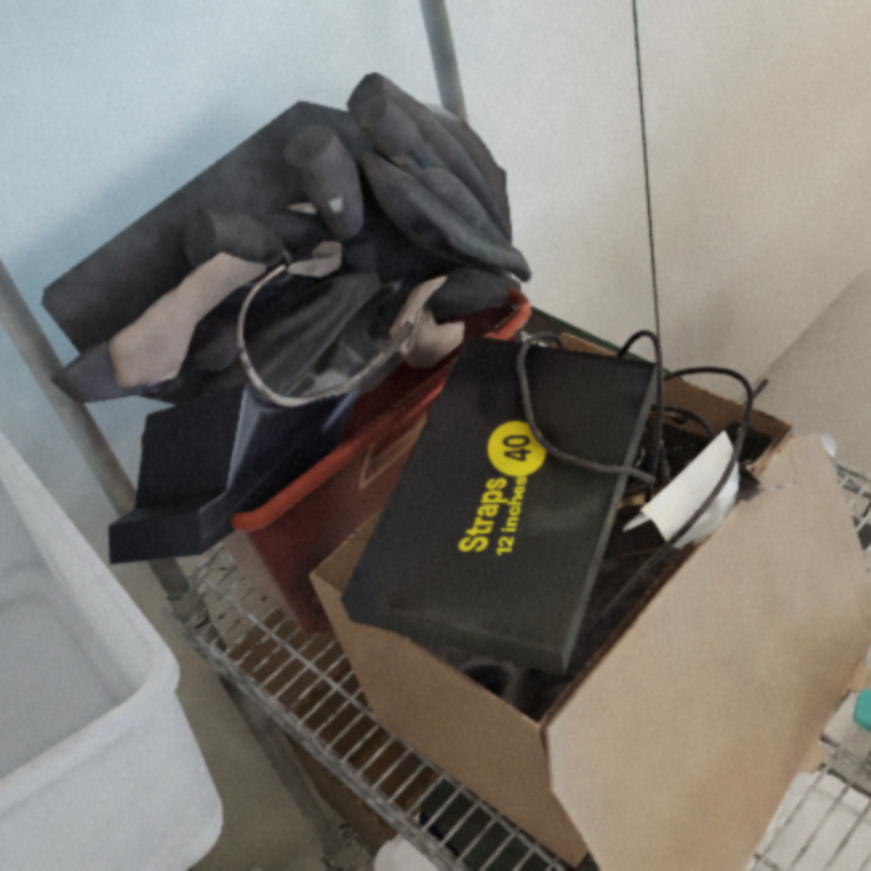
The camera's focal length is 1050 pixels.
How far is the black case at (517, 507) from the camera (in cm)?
77.4
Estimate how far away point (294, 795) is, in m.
1.348
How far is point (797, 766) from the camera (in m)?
0.824
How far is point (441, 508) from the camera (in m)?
0.742
